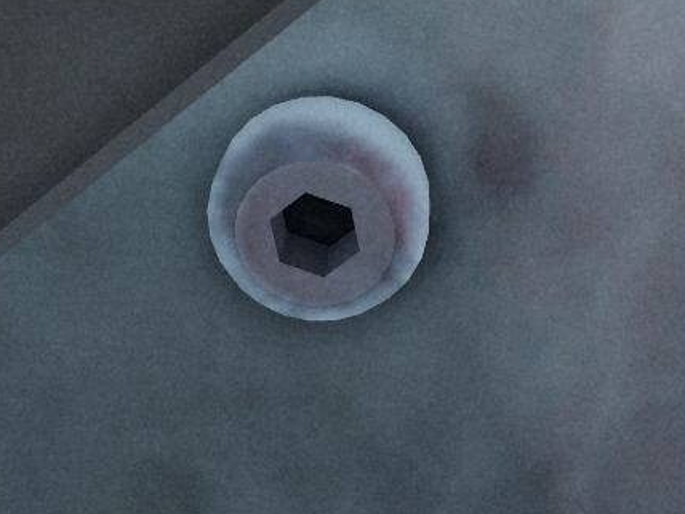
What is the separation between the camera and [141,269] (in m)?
0.08

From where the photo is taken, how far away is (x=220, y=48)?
0.388 ft

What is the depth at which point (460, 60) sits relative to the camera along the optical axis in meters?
0.08

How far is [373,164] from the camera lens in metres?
0.07

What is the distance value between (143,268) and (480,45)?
2.5cm

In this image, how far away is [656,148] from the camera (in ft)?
0.26

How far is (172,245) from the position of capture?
0.08m

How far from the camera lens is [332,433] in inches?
3.48

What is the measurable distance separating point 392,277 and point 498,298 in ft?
0.03

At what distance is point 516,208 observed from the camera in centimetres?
8.0

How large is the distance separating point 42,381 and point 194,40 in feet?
0.13

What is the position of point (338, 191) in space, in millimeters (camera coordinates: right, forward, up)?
(0, 73, 4)

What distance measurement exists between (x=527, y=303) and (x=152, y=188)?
0.079 feet

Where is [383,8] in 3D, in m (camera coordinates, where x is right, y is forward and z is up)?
(0.002, 0.075, 0.014)

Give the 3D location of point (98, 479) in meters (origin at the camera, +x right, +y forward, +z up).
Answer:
(-0.016, 0.091, -0.015)

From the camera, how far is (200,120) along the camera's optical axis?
7.9 centimetres

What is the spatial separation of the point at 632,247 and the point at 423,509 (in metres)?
0.02
